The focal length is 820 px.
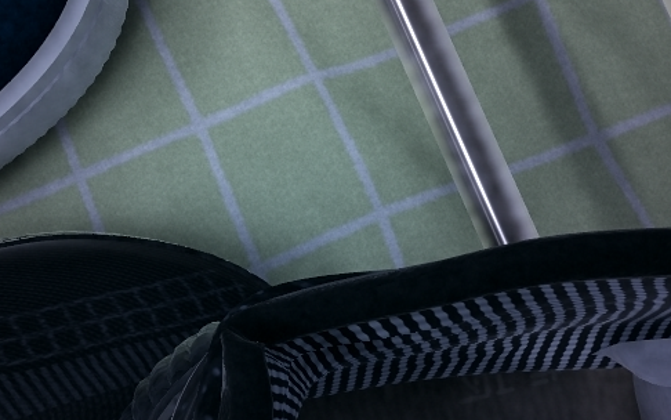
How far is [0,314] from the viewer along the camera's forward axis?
0.625ft

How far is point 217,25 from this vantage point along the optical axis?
0.818 ft

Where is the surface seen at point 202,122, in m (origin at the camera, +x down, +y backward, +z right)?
(-0.027, -0.247, -0.040)

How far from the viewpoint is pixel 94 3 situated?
218 millimetres

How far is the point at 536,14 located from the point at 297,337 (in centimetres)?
18.1

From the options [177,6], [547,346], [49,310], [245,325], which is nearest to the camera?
[245,325]

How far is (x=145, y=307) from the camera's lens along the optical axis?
20.0cm

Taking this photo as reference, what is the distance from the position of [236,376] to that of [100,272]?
0.127 metres

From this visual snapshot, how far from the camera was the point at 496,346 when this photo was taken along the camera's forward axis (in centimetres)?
13.2

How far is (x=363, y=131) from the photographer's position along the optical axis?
24.5cm

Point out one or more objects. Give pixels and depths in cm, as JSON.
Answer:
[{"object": "metal shoe rack", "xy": [492, 172], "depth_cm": 17.9}]

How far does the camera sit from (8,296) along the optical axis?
0.194m

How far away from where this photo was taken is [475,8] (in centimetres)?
25.2

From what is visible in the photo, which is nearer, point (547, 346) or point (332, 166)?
point (547, 346)

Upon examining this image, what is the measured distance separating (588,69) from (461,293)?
0.592ft

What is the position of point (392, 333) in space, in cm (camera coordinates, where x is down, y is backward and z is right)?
(1.6, -10.3, 0.7)

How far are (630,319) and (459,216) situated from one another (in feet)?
0.391
